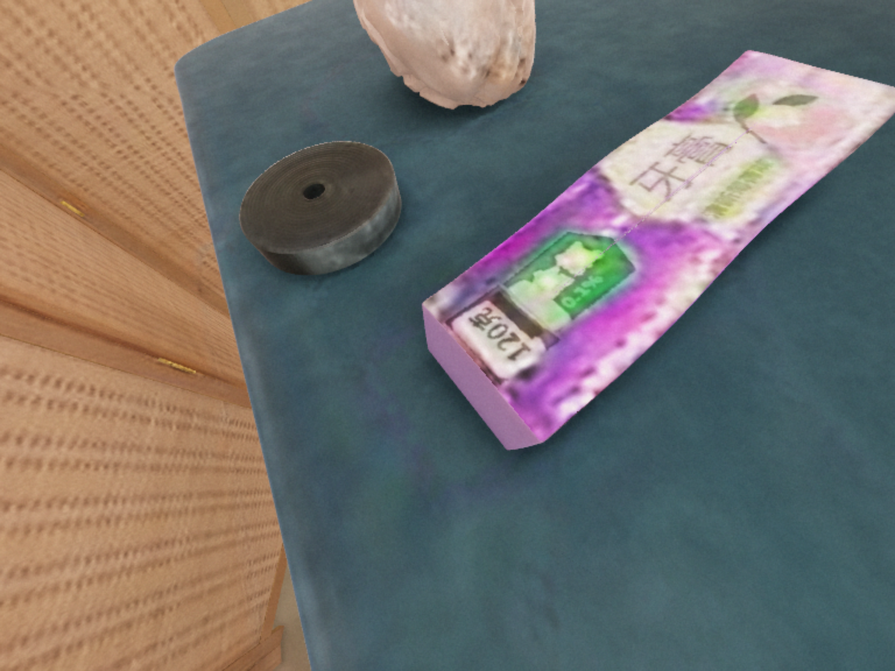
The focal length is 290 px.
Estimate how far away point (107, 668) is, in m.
0.372
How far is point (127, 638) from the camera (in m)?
0.393
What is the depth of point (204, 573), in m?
0.500
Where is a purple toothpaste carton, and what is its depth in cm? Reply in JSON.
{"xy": [557, 312], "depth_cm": 8.1}
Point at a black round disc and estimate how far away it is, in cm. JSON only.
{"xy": [293, 204], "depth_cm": 15.1}
